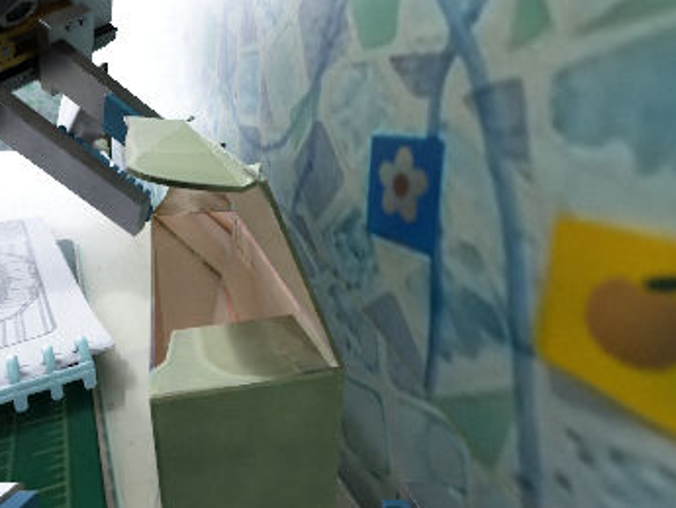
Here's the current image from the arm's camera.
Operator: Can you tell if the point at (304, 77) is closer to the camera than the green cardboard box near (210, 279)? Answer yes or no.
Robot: Yes.
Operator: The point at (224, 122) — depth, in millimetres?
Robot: 179 millimetres.
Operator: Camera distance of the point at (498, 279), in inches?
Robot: 3.0 inches.
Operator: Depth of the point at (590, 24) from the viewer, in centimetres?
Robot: 6.0 centimetres.
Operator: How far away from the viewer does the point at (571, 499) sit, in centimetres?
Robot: 7.1 centimetres.
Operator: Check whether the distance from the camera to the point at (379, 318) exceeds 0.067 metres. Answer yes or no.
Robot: Yes.
